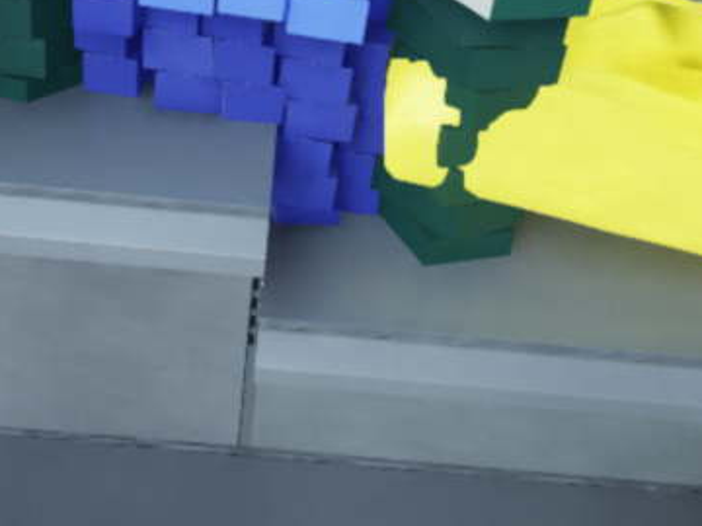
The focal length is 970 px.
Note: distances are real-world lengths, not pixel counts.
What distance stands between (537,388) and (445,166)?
153 mm

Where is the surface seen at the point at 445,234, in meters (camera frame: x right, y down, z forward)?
(0.065, -0.020, 0.673)

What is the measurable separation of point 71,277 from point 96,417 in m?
0.199

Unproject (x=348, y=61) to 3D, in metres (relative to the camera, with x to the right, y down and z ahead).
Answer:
(-0.002, -0.135, 0.648)

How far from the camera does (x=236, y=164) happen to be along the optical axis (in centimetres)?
60.5

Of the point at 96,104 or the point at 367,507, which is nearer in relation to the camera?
the point at 96,104

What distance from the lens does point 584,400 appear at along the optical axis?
2.011 feet

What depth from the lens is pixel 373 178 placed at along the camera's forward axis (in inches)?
28.25

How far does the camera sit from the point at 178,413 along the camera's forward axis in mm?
1123

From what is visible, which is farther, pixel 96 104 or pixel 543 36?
pixel 96 104

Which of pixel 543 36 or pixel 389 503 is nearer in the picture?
pixel 543 36

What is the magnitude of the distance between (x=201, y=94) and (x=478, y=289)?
229mm

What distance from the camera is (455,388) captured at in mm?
605

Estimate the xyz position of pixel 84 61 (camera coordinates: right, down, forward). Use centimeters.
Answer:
(-18.2, -13.8, 65.1)

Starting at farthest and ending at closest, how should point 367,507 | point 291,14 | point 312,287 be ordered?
point 367,507 > point 312,287 > point 291,14

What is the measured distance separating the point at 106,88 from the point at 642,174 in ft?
1.194

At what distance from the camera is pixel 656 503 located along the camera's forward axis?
3.839 feet

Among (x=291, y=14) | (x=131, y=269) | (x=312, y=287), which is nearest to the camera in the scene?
(x=291, y=14)

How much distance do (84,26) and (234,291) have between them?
462mm

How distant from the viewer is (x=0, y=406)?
110.7 cm

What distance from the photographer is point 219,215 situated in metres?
0.553

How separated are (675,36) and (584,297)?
189 millimetres

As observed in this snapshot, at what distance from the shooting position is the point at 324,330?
616 millimetres
